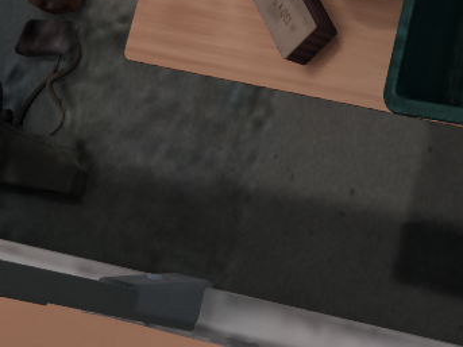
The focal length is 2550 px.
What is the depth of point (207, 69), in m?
2.761
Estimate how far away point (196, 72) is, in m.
2.771
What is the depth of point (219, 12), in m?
2.767
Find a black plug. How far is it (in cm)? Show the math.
Location: (45, 37)
Opposite edges: (47, 19), (47, 55)
Apparent span = 55 − 19 = 36 px
Actual span ≈ 5.1 cm
Depth = focal length × actual span / apparent span = 2550 × 5.1 / 36 = 361.2 cm
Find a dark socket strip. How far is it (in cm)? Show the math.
Location: (50, 170)
Opposite edges: (35, 190), (45, 141)
Apparent span = √((45 − 35)² + (190 − 141)²) = 50 px
Actual span ≈ 6.8 cm
Depth = focal length × actual span / apparent span = 2550 × 6.8 / 50 = 346.8 cm
